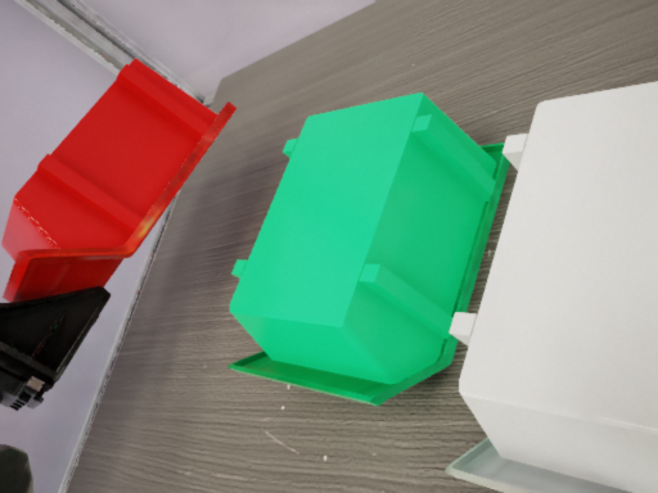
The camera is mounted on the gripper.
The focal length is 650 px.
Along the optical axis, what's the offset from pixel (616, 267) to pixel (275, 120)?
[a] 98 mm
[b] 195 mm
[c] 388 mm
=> [c] 388 mm
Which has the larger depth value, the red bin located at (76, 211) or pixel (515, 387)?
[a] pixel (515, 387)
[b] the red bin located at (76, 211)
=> [b] the red bin located at (76, 211)
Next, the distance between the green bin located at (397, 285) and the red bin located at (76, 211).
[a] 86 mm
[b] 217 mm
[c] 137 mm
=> [b] 217 mm
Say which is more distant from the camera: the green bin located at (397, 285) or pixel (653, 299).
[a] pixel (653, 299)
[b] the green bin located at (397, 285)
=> [b] the green bin located at (397, 285)
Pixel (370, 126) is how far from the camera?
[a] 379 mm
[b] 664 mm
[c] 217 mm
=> [a] 379 mm
